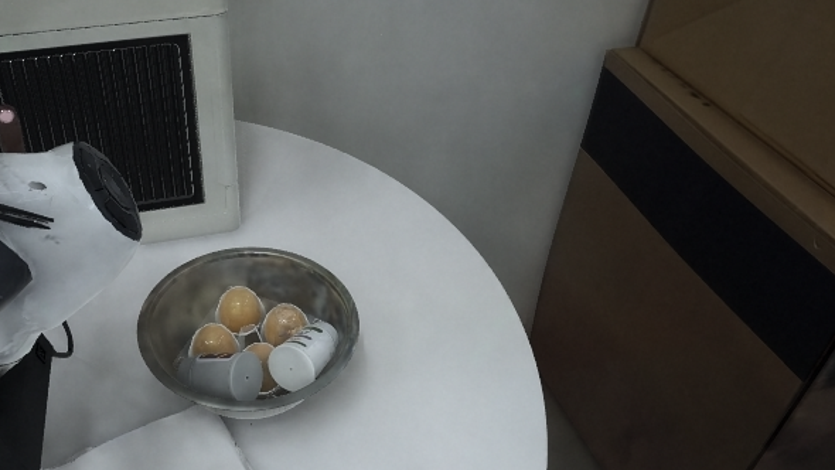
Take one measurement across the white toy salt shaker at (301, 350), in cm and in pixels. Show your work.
Actual size ≈ 3.9 cm
Edges: (291, 336), (318, 373)
Size in pixels = √((318 − 291)² + (373 − 336)²) = 46 px
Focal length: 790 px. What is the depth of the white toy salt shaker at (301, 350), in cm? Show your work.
Depth = focal length × actual size ÷ size in pixels = 790 × 3.9 ÷ 46 = 67.0 cm
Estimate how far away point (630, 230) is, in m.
1.287
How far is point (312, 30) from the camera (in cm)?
113.9
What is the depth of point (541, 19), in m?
1.220
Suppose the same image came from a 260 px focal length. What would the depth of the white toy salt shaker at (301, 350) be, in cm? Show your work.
Depth = focal length × actual size ÷ size in pixels = 260 × 3.9 ÷ 46 = 22.0 cm
